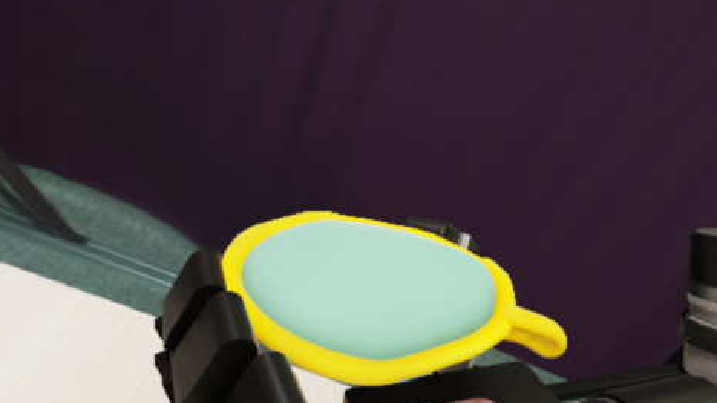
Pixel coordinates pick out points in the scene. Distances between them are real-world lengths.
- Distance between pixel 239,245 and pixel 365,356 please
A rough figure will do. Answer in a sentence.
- Pixel 365,356 lies at a distance from pixel 239,245 of about 8 centimeters.
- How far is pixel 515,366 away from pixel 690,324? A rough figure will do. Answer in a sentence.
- The straight-line distance between pixel 515,366 and pixel 690,324 is 14 centimeters.
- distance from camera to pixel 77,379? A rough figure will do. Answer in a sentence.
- The camera is separated from pixel 77,379 by 49 centimeters.
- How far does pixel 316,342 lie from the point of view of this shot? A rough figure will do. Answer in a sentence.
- Relative to the camera, pixel 316,342 sits at a depth of 19 centimeters.
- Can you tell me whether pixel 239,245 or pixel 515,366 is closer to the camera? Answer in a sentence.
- Checking pixel 239,245 against pixel 515,366, the one with less depth is pixel 239,245.
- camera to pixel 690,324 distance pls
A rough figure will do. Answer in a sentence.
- Measured from the camera, pixel 690,324 is 37 centimeters away.
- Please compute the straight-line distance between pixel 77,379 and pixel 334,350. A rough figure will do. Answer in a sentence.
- The distance of pixel 77,379 from pixel 334,350 is about 43 centimeters.
